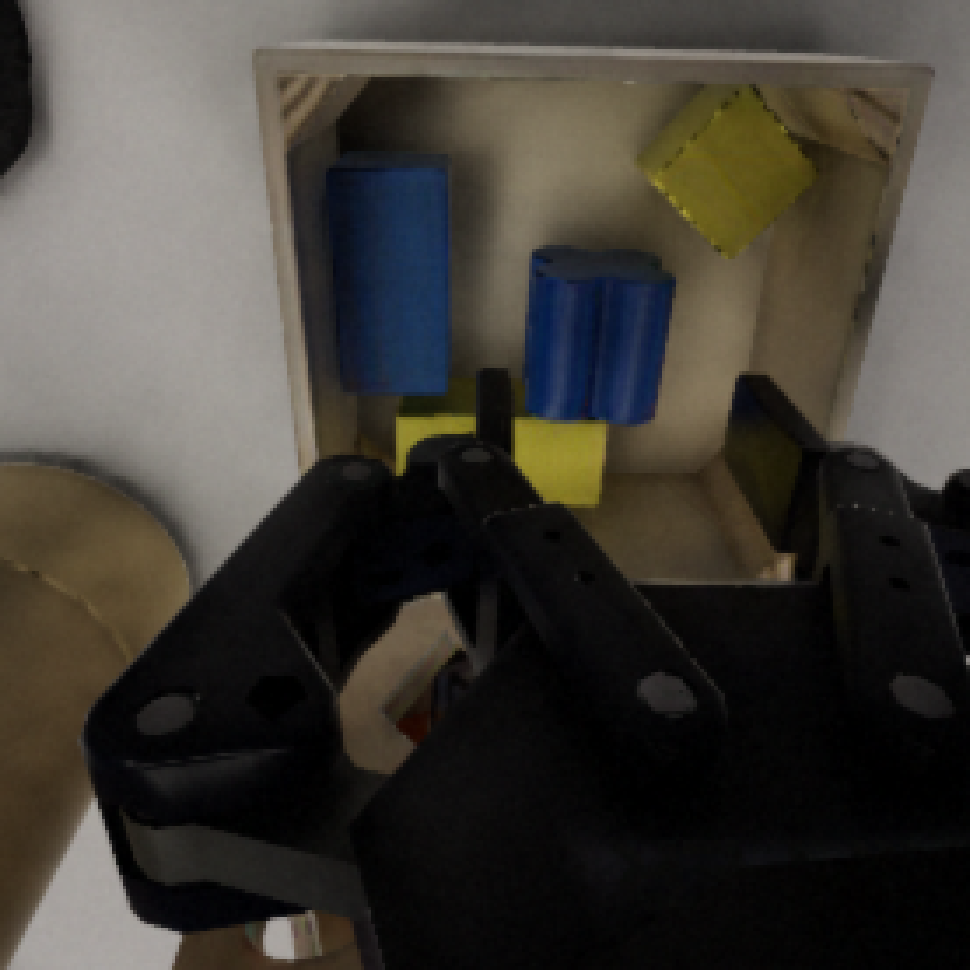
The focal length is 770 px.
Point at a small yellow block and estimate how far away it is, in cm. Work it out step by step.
Pixel: (744, 152)
Edge pixels: (679, 114), (780, 215)
Apparent size = sqrt((780 - 679)^2 + (215 - 114)^2) = 143 px
Physical size: about 3.6 cm
Distance from the camera = focal length * physical size / apparent size = 770 * 3.6 / 143 = 19.4 cm
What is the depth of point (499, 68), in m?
0.147
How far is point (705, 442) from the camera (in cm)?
25.1
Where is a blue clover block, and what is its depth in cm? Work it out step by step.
Pixel: (593, 330)
Edge pixels: (593, 415), (604, 252)
Apparent size = sqrt((604 - 593)^2 + (415 - 252)^2) = 163 px
Physical size: about 4.4 cm
Distance from the camera = focal length * physical size / apparent size = 770 * 4.4 / 163 = 20.8 cm
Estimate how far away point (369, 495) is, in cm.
11.2
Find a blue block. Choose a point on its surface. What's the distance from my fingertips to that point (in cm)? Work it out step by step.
Where the fingertips would meet: pixel (619, 403), depth: about 17.3 cm
Blue block: pixel (383, 190), depth: about 18.6 cm
Ahead = object depth - fingertip depth = 18.6 - 17.3 = 1.3 cm
Right of the fingertips: about -5.4 cm
Down from the fingertips: about -5.1 cm
Straight-line distance = sqrt(ahead^2 + right^2 + down^2) = sqrt(1.3^2 + (-5.4)^2 + (-5.1)^2) = 7.5 cm
